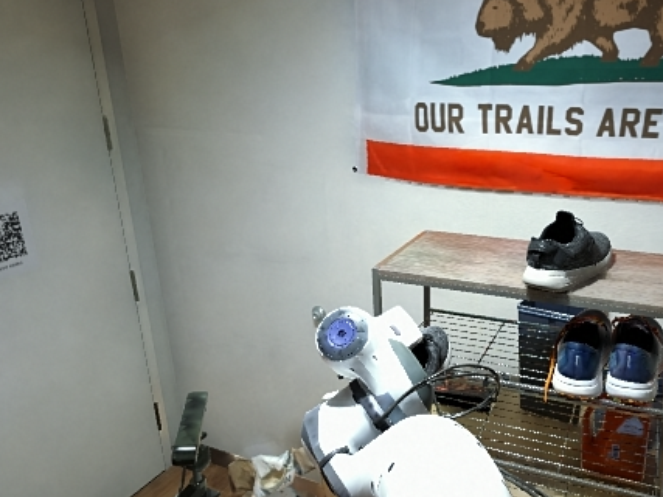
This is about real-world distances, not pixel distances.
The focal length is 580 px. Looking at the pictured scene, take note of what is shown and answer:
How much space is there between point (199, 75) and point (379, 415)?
1.826 metres

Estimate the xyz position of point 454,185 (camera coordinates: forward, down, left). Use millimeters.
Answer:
(1775, -197, -386)

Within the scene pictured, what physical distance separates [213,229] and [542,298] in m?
1.649

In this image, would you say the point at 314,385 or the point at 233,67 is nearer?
the point at 233,67

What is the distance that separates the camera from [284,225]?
2.236 m

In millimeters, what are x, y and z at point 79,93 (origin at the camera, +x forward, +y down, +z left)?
(2314, -571, 902)

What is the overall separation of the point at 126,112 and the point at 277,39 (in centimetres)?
80.4

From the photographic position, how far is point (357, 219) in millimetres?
2041

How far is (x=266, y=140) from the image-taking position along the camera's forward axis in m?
2.164

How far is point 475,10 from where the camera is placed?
155.6 centimetres

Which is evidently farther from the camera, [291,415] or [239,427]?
[239,427]

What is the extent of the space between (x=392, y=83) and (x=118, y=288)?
1470 mm

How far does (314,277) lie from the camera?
223.0 centimetres

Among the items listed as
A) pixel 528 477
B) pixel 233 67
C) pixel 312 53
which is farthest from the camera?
pixel 233 67

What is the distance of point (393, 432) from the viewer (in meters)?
0.557

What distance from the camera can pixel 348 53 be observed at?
187.0 centimetres

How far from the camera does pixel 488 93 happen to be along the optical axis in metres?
1.590
